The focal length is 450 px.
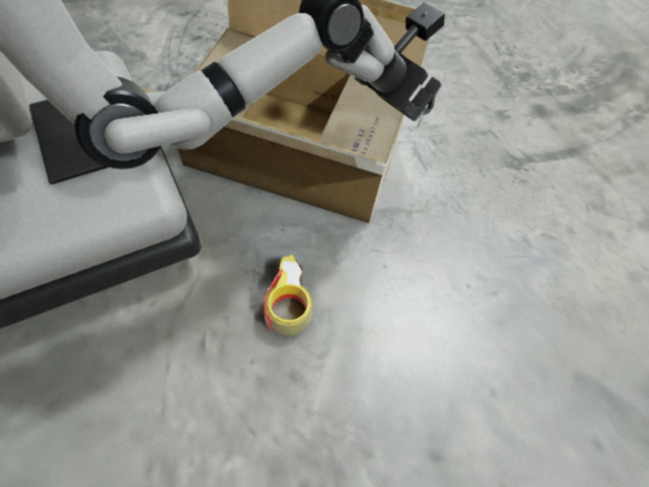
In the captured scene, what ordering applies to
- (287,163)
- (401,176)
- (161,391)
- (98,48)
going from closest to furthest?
1. (161,391)
2. (287,163)
3. (401,176)
4. (98,48)

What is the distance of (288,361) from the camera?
82.7 centimetres

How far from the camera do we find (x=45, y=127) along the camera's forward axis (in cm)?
79.8

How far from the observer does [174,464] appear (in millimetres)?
730

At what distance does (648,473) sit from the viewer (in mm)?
772

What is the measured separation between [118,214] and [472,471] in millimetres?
722

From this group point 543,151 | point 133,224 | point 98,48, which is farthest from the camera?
point 98,48

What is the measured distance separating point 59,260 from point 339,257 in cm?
50.7

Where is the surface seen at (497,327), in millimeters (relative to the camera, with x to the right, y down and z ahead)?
(342, 166, 890)

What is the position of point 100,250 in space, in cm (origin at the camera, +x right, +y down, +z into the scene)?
(-36.0, 1.1, 72.3)

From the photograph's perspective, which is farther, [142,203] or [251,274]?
[251,274]

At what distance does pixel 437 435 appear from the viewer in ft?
2.558

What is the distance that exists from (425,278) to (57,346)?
71.2 cm

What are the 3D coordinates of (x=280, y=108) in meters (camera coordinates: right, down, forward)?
(-0.113, -0.346, 1.149)

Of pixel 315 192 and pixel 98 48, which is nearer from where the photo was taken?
pixel 315 192

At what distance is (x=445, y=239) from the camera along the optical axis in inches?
38.83

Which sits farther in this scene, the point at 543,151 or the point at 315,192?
the point at 543,151

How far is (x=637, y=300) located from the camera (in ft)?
3.089

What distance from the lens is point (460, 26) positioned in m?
1.388

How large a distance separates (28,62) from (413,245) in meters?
0.747

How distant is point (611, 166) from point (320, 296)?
2.701 feet

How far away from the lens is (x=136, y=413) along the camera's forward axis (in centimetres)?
76.5

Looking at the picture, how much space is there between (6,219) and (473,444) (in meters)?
0.851
